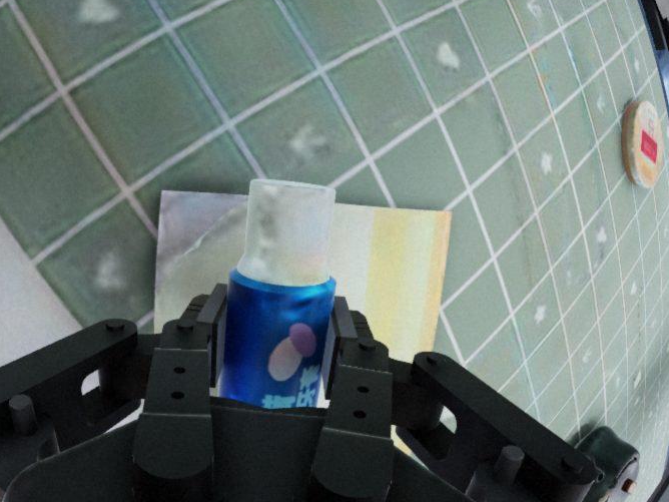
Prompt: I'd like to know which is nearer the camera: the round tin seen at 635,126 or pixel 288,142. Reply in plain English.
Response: Checking the round tin seen at 635,126 against pixel 288,142, the one with less depth is pixel 288,142.

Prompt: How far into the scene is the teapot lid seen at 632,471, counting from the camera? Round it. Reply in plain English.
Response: The camera is separated from the teapot lid seen at 632,471 by 0.32 m.

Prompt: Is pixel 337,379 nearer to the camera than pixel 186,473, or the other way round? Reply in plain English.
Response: Of pixel 337,379 and pixel 186,473, the one nearer the lens is pixel 186,473.

